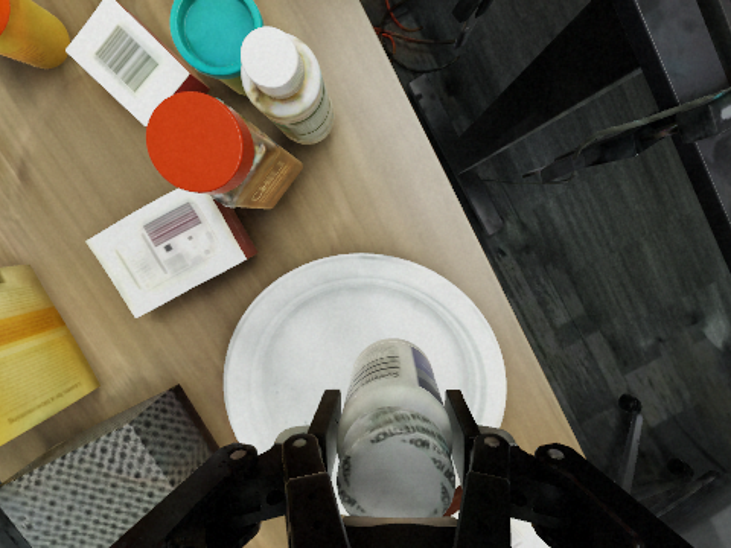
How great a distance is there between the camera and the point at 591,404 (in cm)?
139.7

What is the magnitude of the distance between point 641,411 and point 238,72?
1854 millimetres

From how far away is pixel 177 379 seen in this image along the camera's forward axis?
0.30m

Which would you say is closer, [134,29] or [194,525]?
[194,525]

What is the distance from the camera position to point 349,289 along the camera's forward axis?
0.28 metres

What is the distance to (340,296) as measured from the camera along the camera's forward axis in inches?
10.91

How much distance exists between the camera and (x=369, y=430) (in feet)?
0.37

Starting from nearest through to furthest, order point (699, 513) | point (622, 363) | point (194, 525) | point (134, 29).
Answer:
point (194, 525) → point (134, 29) → point (699, 513) → point (622, 363)

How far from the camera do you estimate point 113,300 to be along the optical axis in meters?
0.29

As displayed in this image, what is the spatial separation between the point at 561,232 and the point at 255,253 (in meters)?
1.33

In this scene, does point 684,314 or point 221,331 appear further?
point 684,314

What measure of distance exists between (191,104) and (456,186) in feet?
4.02

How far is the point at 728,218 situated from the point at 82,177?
20.99 inches

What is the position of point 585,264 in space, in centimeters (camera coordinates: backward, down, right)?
(-130.5, -4.0, 86.4)

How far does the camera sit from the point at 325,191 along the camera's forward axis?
267 mm

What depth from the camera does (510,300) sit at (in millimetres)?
1340

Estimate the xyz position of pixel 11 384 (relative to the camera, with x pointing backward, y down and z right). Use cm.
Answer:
(-24.0, 7.2, -23.0)
